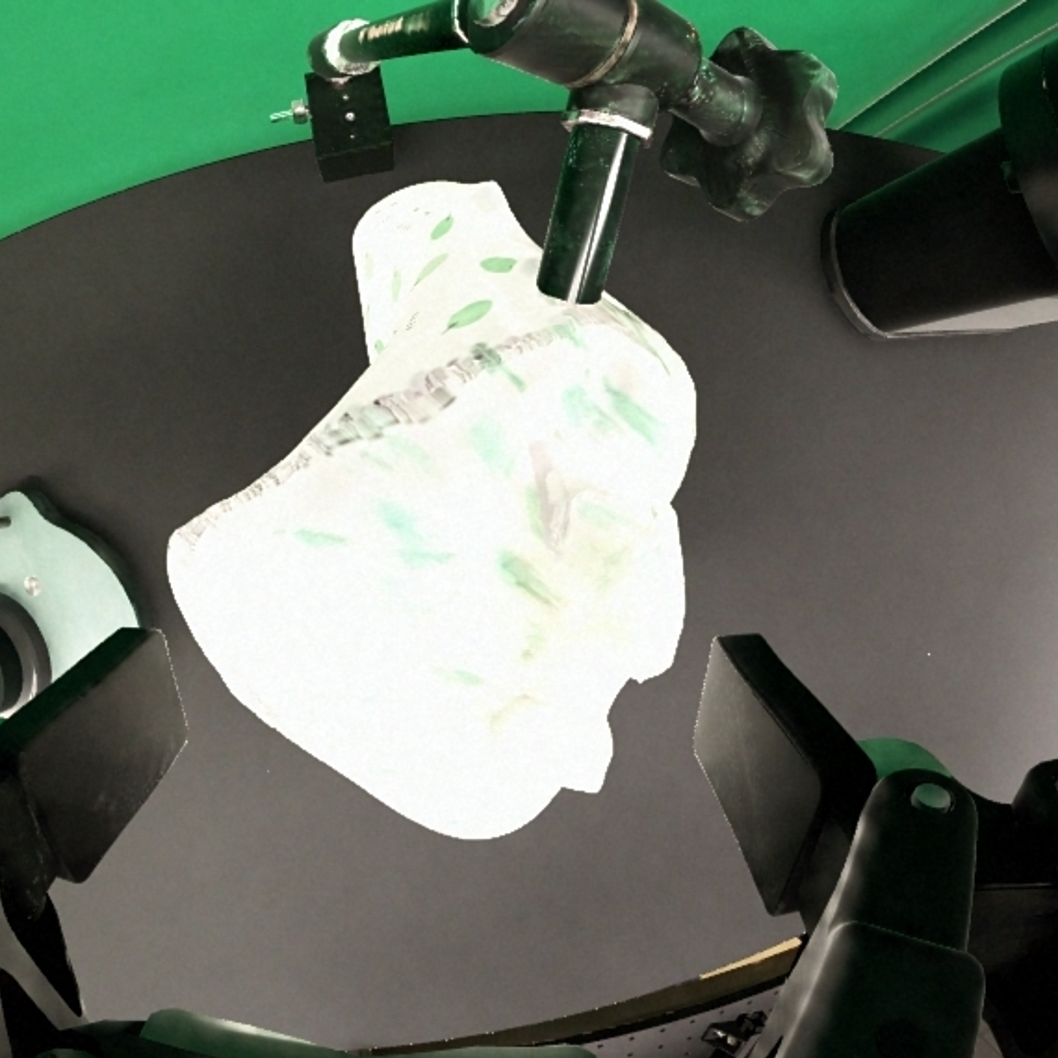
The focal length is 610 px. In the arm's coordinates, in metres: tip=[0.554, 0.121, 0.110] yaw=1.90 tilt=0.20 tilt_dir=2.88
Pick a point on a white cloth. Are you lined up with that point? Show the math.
White cloth: at (494, 678)
Going straight down, the gripper lands at: (428, 603)
Offset right in the picture ≈ 0.016 m
Offset up in the picture ≈ -0.018 m
Picture right, in the arm's axes = (cos(yaw), sin(yaw)) = (cos(1.90), sin(1.90)) = (-0.323, 0.946)
Picture up, in the arm's axes = (-sin(yaw), cos(yaw)) = (-0.946, -0.323)
Move = offset right × picture right + offset up × picture up = 0.016 × (-0.323, 0.946) + (-0.018) × (-0.946, -0.323) = (0.012, 0.021) m
New position = tip + move = (0.554, 0.121) + (0.012, 0.021) = (0.566, 0.142) m
Length of the move = √(0.012² + 0.021²) = 0.024 m
Lined up (within 0.02 m)? 0.024 ≥ 0.02, so no
